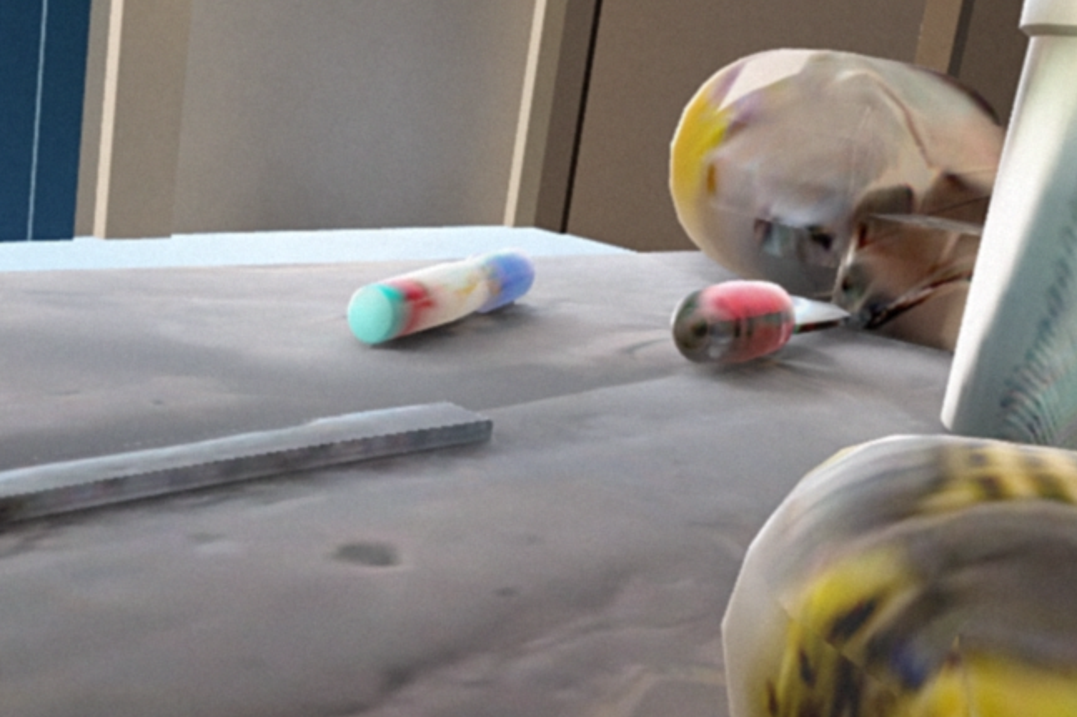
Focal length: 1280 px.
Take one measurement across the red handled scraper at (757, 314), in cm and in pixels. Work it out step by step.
True span ~ 2.6 cm
Opposite edges: (748, 281), (769, 352)
Span in the image = sqrt((769 - 748)**2 + (352 - 281)**2) = 74 px
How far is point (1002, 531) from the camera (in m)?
0.133
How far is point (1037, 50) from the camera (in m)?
0.361
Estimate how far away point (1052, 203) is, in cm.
34.7
